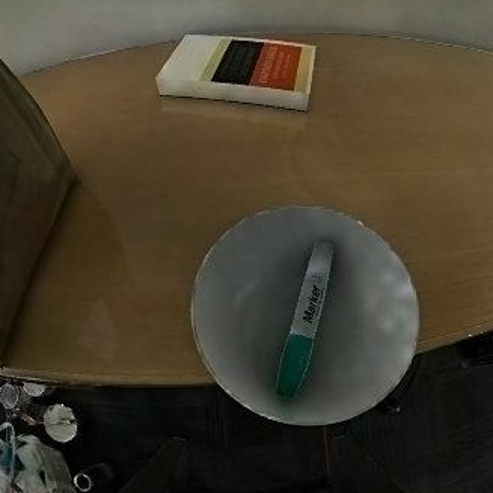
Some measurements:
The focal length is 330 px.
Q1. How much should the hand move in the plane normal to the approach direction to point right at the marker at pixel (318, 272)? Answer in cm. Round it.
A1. Right 5 cm, then down 1 cm.

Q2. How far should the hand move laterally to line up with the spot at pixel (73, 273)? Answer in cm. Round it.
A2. Left 19 cm.

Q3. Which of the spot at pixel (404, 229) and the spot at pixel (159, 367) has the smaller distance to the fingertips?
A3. The spot at pixel (159, 367).

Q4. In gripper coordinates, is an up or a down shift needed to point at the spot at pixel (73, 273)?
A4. Down.

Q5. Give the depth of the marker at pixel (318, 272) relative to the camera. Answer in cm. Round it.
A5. About 27 cm.

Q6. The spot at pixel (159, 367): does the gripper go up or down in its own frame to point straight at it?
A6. Down.

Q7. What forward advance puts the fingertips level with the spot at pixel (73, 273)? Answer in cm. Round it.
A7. About 23 cm.

